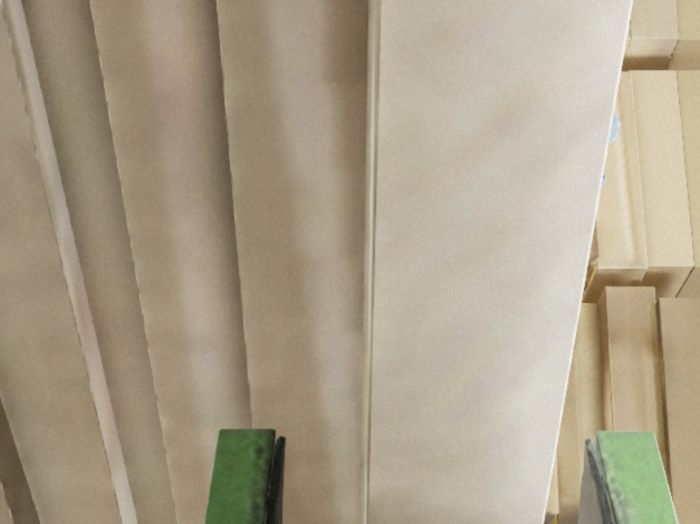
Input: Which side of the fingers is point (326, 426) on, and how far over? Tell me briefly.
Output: About 0.6 inches left.
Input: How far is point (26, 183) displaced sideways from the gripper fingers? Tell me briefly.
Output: About 2.4 inches left, I think.
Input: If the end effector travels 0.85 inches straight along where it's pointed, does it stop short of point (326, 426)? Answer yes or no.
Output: Yes
